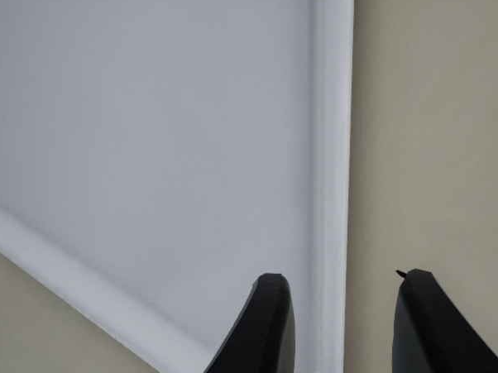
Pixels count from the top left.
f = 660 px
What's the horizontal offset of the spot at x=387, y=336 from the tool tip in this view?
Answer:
Right by 0.6 in.
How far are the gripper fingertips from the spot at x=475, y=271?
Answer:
About 1.8 in.
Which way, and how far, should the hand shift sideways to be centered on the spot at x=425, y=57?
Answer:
Right by 0.7 in.
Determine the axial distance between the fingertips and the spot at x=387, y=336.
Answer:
About 1.8 in.
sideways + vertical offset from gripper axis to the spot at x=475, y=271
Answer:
Right by 1.2 in, down by 0.4 in.
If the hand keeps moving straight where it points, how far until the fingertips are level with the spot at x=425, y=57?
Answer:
About 1.7 in.
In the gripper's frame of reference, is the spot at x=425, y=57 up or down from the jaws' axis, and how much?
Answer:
Up by 1.4 in.
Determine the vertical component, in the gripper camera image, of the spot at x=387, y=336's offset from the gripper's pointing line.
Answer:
Down by 1.7 in.
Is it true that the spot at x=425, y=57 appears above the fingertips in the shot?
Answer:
Yes.
